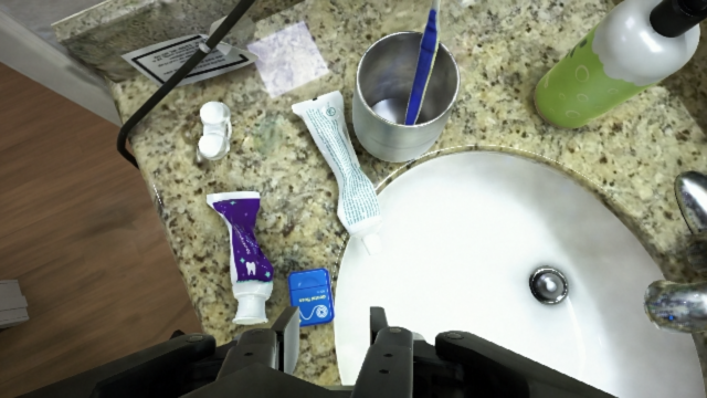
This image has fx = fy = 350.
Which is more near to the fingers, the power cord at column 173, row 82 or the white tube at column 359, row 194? The white tube
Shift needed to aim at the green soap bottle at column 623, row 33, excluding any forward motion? 204 millimetres right; 183 millimetres up
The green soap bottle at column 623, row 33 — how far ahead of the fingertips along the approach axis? 82 millimetres
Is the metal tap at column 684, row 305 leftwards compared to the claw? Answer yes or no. No
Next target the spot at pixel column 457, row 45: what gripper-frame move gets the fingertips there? 124 millimetres right; 240 millimetres up; 213 millimetres forward
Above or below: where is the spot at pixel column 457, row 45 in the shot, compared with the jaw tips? Above
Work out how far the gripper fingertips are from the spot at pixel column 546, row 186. 374 millimetres
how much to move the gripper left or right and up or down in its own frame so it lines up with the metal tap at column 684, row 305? 262 millimetres right; 17 millimetres down
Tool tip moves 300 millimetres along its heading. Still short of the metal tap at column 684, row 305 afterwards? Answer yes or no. No
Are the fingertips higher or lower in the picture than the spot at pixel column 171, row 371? Higher
